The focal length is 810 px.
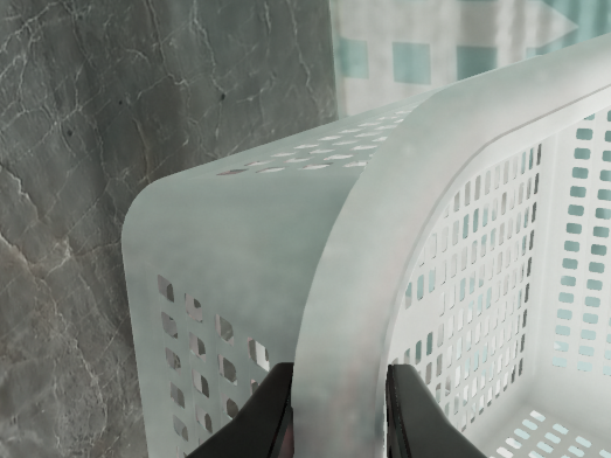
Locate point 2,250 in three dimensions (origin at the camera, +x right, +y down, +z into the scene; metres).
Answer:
(-0.136, 0.010, 0.375)

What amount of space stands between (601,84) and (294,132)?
1.237 ft

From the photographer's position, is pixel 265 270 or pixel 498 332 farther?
pixel 498 332

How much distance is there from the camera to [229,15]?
18.80 inches

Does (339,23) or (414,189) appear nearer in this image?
(414,189)

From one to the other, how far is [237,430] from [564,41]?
46.7cm

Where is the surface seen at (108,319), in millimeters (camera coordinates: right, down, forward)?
(-104, 48, 434)

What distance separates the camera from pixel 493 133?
0.145 m

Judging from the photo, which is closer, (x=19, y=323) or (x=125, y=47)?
(x=19, y=323)

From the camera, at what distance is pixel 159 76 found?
43.9 cm

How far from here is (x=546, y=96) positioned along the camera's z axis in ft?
0.527

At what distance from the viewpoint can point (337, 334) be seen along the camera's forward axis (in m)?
0.125

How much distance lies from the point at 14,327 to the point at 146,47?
0.155 m

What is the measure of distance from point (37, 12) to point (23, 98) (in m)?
0.039

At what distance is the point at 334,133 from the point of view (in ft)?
0.834

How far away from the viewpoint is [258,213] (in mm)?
179

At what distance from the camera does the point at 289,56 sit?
1.743 ft
